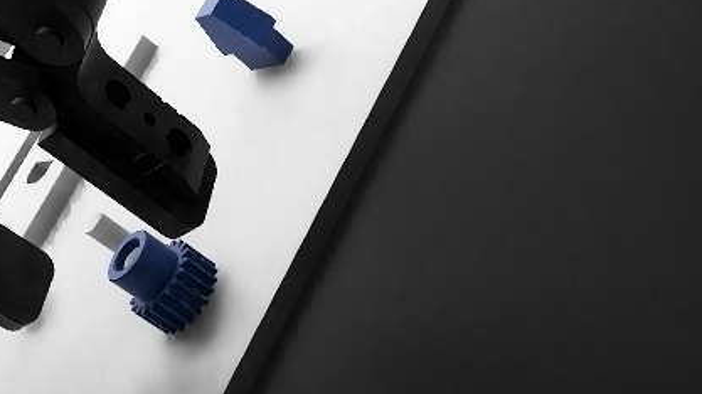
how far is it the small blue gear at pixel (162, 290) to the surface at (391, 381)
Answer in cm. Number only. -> 7.7
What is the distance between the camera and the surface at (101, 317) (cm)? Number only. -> 29.7
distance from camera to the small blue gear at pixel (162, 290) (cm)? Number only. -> 25.4
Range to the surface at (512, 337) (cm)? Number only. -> 18.7
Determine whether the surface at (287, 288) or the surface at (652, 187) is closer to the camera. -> surface at (652, 187)
